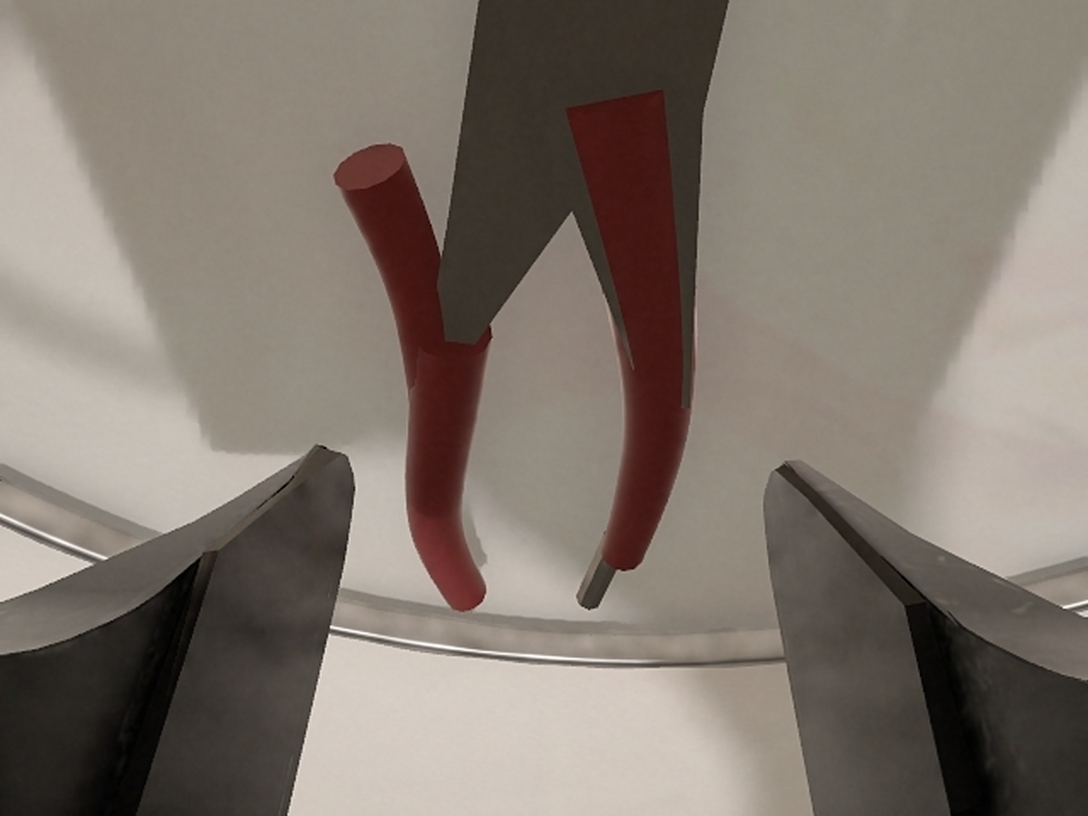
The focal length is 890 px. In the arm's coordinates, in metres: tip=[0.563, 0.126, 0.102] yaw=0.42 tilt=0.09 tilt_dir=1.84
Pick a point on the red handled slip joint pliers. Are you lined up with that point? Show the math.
Red handled slip joint pliers: pixel (527, 128)
Spot straight below the gripper: (554, 385)
Offset right in the picture: about -0.004 m
Offset up in the picture: about 0.054 m
Picture right, in the arm's axes = (cos(yaw), sin(yaw)) = (cos(0.42), sin(0.42)) = (0.913, 0.408)
Picture up, in the arm's axes = (-sin(yaw), cos(yaw)) = (-0.408, 0.913)
Move = offset right * picture right + offset up * picture up = -0.004 * (0.913, 0.408) + 0.054 * (-0.408, 0.913) = (-0.026, 0.048) m
Goal = tip + move = (0.563, 0.126) + (-0.026, 0.048) = (0.537, 0.174) m
Length of the move = sqrt((-0.026)^2 + 0.048^2) = 0.055 m
Lined up (within 0.02 m)? 0.055 >= 0.02, so no
